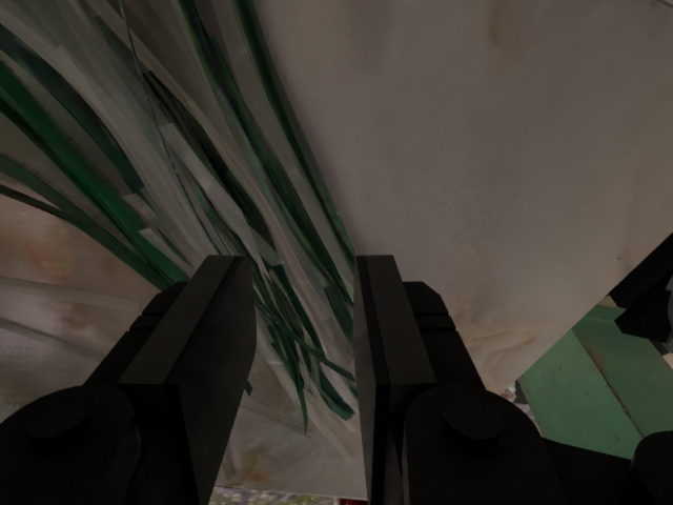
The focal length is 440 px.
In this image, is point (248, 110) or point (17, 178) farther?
point (17, 178)

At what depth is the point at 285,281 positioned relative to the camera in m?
0.306

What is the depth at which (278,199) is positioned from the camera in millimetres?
246

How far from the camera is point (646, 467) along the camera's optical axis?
0.118 ft

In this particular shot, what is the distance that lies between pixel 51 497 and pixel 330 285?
263 millimetres

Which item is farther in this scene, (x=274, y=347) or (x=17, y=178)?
(x=274, y=347)

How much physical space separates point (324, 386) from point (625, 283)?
26.4cm

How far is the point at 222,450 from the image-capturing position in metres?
0.064

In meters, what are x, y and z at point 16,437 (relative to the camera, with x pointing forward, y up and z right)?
(0.039, -0.016, -0.028)

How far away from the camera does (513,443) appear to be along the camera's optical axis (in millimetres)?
38

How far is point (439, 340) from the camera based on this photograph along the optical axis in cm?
6.1

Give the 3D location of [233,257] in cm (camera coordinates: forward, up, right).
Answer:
(7.7, -0.1, -1.8)

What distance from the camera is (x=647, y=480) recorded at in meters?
0.035

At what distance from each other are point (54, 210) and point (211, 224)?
0.090 metres

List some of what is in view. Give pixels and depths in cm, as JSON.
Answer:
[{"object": "long whitish strip", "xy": [62, 28], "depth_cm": 20.0}, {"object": "long green strip", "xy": [207, 62], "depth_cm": 20.1}, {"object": "white strip", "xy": [108, 302], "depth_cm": 32.1}, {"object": "translucent plastic strip", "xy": [161, 72], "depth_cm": 20.4}]

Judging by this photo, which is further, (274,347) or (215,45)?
(274,347)

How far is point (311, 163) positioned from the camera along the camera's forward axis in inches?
9.59

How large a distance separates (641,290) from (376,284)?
365 mm
